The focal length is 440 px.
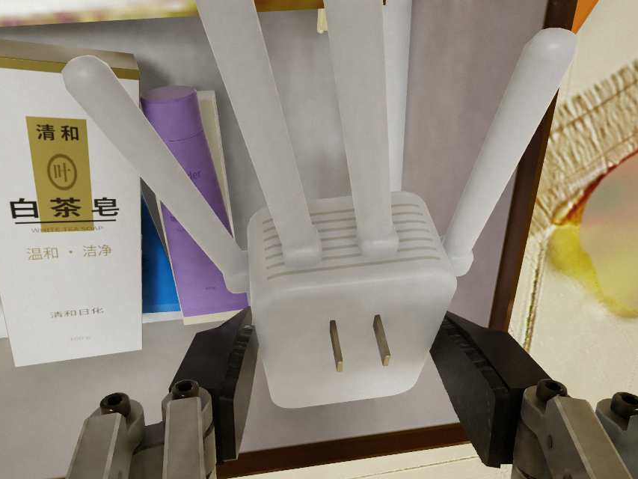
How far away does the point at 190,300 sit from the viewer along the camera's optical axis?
235 millimetres

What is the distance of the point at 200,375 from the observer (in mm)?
101

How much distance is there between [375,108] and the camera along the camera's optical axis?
0.079 m

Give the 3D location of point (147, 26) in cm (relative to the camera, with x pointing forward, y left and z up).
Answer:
(19.8, 7.7, 9.6)

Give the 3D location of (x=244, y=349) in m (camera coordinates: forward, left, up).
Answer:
(0.117, 0.020, -0.029)

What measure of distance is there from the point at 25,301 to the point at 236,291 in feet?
0.379

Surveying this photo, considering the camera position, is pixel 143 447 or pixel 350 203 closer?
pixel 143 447

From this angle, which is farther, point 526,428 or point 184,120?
point 184,120

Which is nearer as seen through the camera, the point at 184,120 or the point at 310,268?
the point at 310,268

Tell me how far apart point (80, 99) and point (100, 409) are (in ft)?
0.188

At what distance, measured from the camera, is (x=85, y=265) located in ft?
0.619

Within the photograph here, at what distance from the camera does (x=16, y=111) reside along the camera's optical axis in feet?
0.490

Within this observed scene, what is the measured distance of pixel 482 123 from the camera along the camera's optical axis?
0.160m

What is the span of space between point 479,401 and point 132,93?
0.151 metres

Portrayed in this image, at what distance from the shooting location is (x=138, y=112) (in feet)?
0.276

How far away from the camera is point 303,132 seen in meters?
0.229

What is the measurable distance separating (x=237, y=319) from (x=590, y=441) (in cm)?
9.3

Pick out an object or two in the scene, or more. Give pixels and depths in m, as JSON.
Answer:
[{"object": "white wifi repeater", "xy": [340, 276], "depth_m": 0.112}]
